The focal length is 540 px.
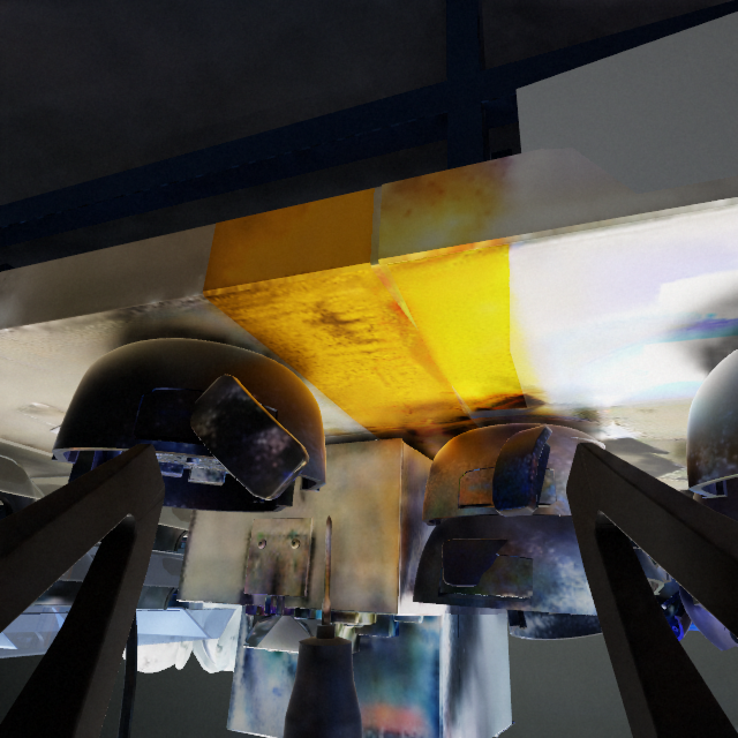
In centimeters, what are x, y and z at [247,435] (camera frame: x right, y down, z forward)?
(-3.1, 1.7, 13.6)

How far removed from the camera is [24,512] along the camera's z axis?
0.261 feet

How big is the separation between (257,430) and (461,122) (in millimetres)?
549

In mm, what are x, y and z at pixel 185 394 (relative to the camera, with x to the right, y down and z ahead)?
(-50, 7, 147)

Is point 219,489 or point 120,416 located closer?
point 120,416

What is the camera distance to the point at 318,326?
0.16 metres

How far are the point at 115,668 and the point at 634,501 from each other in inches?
3.75

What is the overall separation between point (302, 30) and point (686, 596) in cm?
91.2

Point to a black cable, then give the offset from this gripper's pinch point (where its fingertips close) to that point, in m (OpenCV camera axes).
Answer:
(133, 650), offset (-0.104, 0.105, 0.125)

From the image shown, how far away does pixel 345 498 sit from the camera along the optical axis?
25.3 centimetres

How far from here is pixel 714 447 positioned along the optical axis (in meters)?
0.14

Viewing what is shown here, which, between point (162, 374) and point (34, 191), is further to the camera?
point (34, 191)

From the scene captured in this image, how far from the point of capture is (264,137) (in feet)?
2.29

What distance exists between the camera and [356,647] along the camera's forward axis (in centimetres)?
26.9

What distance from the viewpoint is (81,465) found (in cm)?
19.0

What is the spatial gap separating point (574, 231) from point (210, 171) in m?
0.69

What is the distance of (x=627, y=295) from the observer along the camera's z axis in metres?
0.14

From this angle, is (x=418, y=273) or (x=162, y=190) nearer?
(x=418, y=273)
